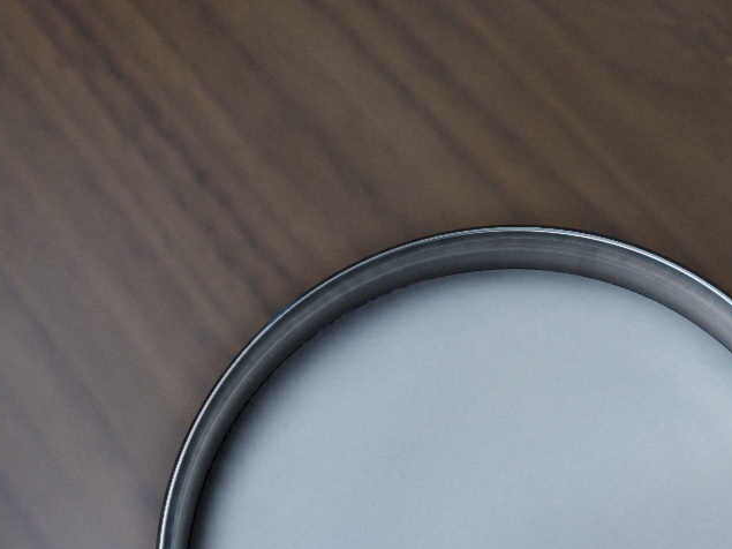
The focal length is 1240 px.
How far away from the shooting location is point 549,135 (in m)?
0.188

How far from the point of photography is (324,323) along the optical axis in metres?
0.174

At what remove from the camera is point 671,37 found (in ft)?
0.637

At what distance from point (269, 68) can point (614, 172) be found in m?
0.057

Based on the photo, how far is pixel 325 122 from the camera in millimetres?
194

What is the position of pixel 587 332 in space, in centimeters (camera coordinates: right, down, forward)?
(3.0, 0.8, 16.9)

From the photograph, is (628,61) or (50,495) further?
(628,61)

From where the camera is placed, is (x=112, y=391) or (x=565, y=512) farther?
(x=112, y=391)

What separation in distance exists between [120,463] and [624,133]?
0.088 meters

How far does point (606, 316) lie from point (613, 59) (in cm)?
4.6

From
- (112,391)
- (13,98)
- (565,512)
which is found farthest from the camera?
(13,98)

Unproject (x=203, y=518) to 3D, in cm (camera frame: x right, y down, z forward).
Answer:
(-2.1, 3.2, 16.3)

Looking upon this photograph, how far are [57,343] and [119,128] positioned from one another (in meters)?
0.037

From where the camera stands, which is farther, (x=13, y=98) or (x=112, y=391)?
(x=13, y=98)

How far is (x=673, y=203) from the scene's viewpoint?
0.180 m

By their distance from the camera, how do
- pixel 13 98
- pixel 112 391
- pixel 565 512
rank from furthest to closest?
pixel 13 98 → pixel 112 391 → pixel 565 512

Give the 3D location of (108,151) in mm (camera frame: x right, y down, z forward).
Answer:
(-40, -19, 197)

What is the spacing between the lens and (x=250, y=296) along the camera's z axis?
18.2 cm

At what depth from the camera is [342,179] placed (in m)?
0.189

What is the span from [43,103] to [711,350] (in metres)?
0.111

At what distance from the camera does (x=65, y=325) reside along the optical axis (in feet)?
0.601

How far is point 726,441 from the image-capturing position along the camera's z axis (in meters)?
0.159

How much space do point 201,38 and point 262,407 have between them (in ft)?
0.222
